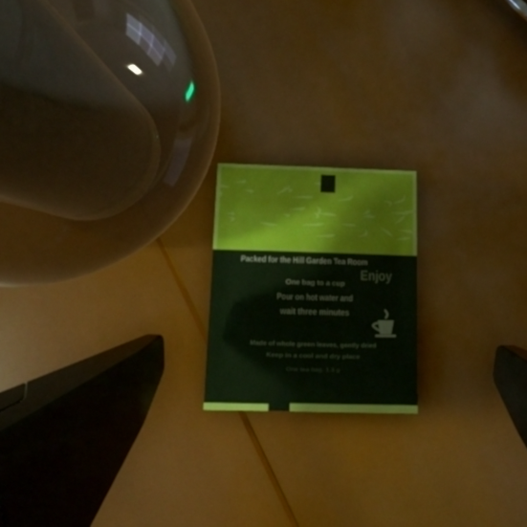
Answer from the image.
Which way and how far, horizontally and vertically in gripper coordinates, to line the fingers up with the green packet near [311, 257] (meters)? 0.005 m to the left, 0.022 m up.
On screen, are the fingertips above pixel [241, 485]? Yes.
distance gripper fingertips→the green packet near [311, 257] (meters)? Roughly 0.032 m.
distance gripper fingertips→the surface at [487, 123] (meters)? Roughly 0.095 m.
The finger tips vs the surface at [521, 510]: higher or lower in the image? Higher.
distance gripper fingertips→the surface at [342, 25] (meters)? Roughly 0.111 m.
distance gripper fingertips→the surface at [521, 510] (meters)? Roughly 0.081 m.
